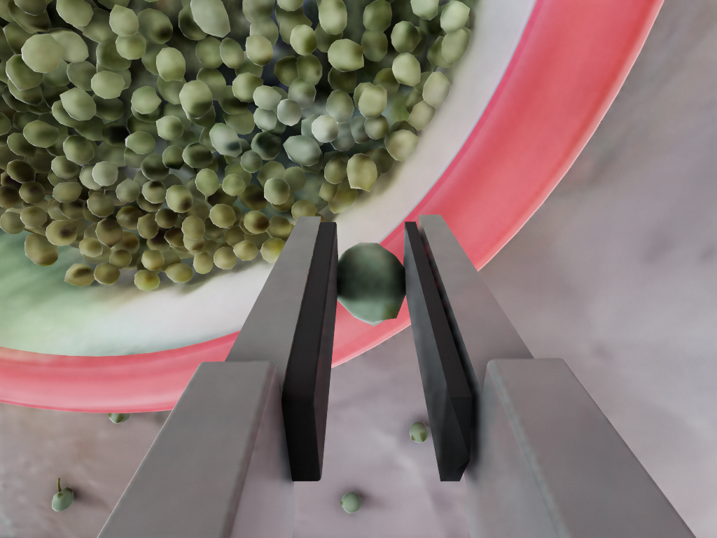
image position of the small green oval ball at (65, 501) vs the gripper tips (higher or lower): lower
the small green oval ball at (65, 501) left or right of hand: left
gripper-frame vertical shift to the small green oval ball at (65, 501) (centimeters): down 26
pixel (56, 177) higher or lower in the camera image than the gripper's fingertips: higher
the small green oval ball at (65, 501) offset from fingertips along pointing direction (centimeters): 12
